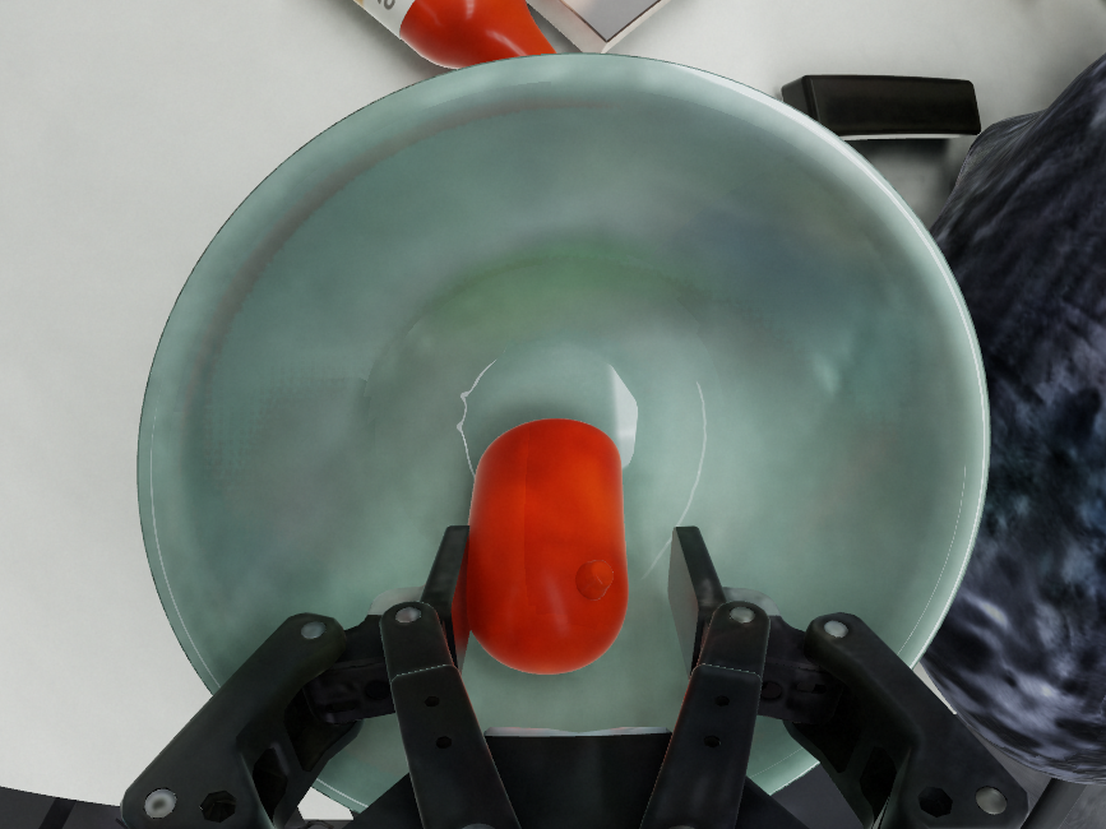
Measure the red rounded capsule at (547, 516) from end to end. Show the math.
Actual size ≈ 6.4 cm
Edges: (547, 418), (547, 674)
Size in the image = 674 − 418 = 256 px
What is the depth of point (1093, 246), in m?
0.08
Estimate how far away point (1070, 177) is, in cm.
8.1
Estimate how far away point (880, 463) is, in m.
0.13
